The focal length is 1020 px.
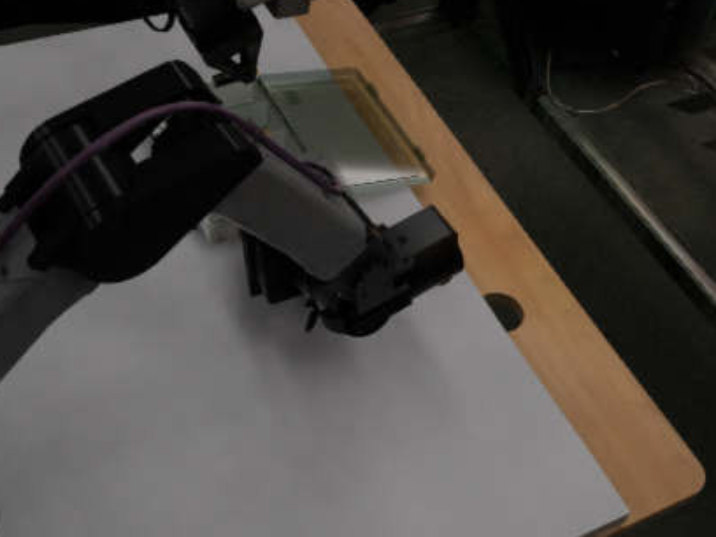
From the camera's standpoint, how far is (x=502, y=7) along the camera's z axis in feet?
7.284

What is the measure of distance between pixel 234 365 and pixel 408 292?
19.1 centimetres

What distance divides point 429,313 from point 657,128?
4.725 ft

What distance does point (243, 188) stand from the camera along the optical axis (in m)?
0.648

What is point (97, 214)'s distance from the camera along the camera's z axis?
1.903 ft

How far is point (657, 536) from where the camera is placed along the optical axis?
1635mm

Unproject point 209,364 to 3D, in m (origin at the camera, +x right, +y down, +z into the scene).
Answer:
(-0.138, 0.089, 0.950)

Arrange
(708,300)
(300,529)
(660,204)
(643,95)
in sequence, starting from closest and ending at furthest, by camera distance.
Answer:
(300,529) → (708,300) → (660,204) → (643,95)

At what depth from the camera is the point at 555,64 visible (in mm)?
2385

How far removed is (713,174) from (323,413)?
5.030ft

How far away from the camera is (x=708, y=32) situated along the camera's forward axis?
2305mm

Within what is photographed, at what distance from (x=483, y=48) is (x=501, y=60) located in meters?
0.075

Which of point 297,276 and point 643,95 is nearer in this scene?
point 297,276

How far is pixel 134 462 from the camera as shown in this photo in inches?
34.64

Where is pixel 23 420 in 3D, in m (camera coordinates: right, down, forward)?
(-0.292, 0.133, 0.896)

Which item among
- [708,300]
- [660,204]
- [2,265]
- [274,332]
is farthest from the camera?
[660,204]

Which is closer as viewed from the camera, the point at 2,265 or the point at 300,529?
the point at 2,265

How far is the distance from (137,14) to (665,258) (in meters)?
1.269

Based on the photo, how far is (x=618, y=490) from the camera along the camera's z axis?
92.7cm

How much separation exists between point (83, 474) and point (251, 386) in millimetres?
166

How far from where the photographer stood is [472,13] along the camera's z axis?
2.365m

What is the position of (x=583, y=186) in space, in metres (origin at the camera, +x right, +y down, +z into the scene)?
(0.476, -0.172, 2.131)
